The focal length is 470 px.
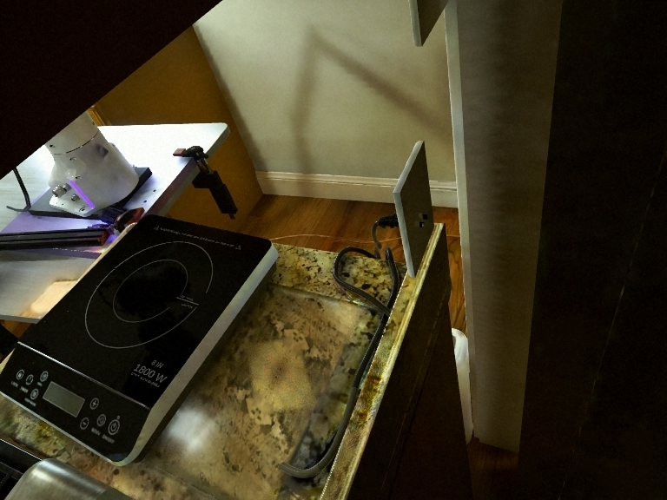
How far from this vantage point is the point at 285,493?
1.706ft

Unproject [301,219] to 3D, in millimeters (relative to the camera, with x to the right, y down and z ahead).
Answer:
(-154, -150, 2289)

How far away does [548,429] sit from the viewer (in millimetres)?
831

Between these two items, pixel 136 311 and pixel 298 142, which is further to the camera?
pixel 298 142

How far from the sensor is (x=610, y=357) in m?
0.607

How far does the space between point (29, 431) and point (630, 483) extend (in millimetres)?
984

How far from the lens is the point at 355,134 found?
6.627ft

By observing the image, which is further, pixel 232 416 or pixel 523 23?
pixel 232 416

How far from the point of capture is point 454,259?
1.889 meters

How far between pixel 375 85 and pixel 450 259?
74.3 centimetres

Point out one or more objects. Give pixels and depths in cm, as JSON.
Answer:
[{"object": "black induction cooktop", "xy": [188, 298], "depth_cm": 67.9}, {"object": "wall outlet", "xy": [407, 204], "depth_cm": 45.9}]

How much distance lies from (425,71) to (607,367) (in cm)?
133.9

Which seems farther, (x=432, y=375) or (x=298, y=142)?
(x=298, y=142)

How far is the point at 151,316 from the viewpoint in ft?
2.204

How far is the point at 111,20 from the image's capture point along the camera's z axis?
0.150 m

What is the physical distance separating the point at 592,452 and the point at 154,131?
1.317 metres

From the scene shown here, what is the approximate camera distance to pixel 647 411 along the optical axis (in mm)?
662

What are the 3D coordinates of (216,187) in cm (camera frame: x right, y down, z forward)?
(-30.2, -16.1, 122.2)
